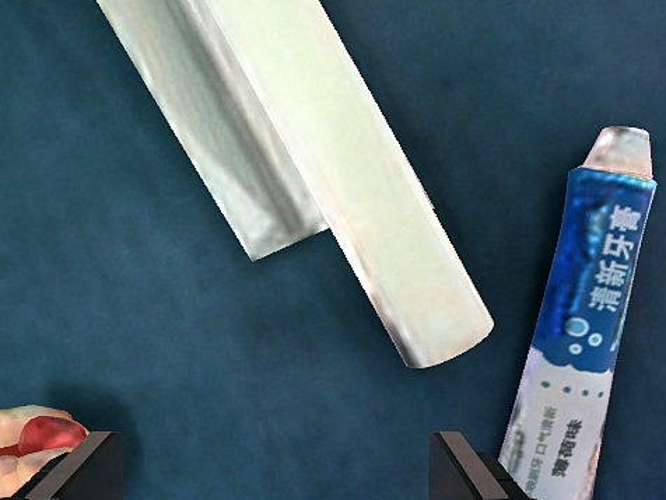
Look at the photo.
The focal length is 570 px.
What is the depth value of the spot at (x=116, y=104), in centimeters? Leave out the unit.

26.1

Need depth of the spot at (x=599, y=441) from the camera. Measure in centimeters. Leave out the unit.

26.8

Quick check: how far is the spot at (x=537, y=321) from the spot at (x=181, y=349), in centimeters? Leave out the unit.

16.7

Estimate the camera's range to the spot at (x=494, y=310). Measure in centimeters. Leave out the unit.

27.5

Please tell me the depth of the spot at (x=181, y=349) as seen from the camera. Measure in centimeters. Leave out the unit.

26.7

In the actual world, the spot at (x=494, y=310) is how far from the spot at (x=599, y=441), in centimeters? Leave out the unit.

7.5

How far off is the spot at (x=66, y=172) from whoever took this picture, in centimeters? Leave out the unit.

26.1

